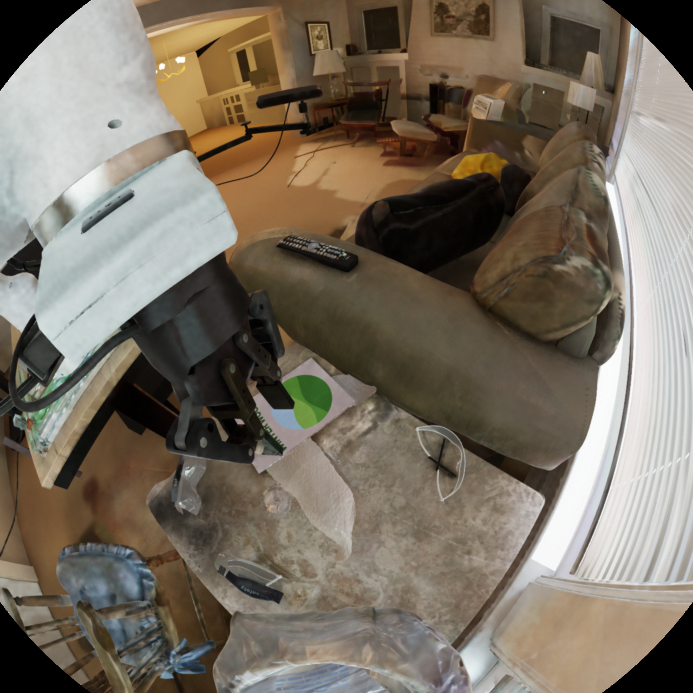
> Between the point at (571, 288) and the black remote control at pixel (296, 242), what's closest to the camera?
point at (571, 288)
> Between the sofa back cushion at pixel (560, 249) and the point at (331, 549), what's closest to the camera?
sofa back cushion at pixel (560, 249)
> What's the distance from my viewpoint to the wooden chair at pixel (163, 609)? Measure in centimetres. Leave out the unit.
44.0
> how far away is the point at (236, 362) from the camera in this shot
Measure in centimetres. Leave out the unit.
18.4
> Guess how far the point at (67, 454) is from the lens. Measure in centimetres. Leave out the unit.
42.2
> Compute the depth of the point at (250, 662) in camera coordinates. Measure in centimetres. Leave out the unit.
15.5
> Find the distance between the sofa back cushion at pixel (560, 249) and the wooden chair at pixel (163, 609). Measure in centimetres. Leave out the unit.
113.3
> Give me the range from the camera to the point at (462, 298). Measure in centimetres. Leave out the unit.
52.3
